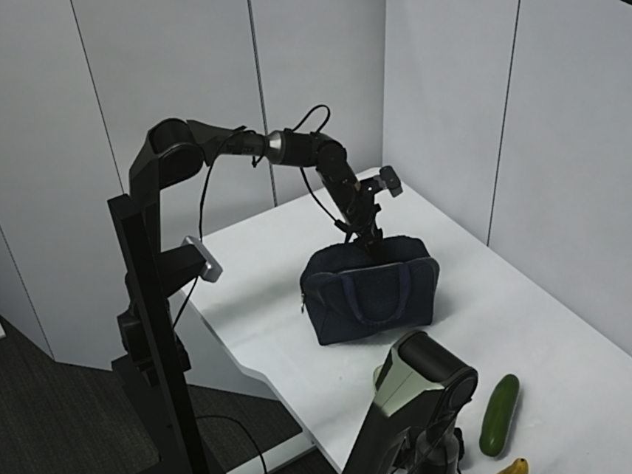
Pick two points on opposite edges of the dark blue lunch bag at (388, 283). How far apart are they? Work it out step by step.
Real size ≈ 26.3 cm
Endpoints: (301, 300), (439, 274)
Apparent size = √((439 − 301)² + (300 − 274)²) = 140 px
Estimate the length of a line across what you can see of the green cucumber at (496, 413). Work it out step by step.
Real size ≈ 4.7 cm
Endpoints: (485, 411), (512, 418)
Apparent size = √((512 − 485)² + (418 − 411)²) = 28 px
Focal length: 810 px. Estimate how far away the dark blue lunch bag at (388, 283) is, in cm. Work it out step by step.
Distance from the camera = focal length × real size / apparent size = 810 × 26.3 / 140 = 152.2 cm
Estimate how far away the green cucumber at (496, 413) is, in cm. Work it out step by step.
Distance from the camera = focal length × real size / apparent size = 810 × 4.7 / 28 = 136.0 cm
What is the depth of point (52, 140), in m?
1.957
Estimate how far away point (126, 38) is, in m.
1.718
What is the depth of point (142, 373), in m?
1.519
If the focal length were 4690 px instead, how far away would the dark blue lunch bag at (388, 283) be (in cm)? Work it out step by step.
Distance from the camera = focal length × real size / apparent size = 4690 × 26.3 / 140 = 881.0 cm
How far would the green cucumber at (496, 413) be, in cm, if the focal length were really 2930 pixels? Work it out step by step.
Distance from the camera = focal length × real size / apparent size = 2930 × 4.7 / 28 = 491.8 cm
